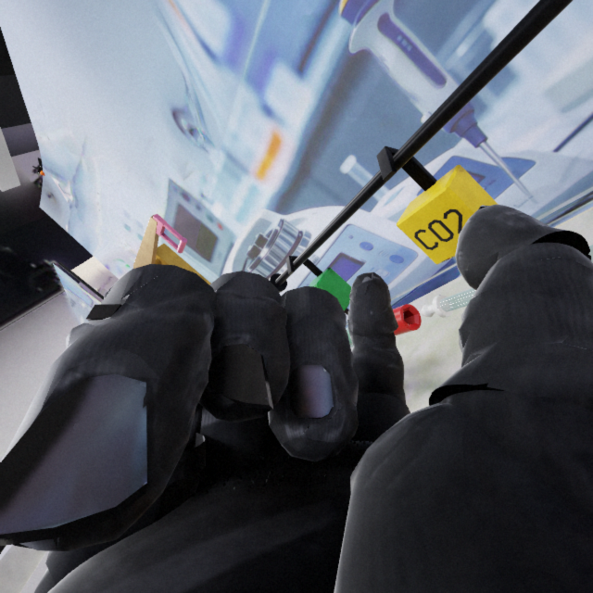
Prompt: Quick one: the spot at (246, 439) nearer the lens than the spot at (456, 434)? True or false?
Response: false

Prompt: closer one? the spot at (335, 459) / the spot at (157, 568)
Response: spot at (157, 568)

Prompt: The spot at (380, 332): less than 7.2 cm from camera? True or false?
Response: false

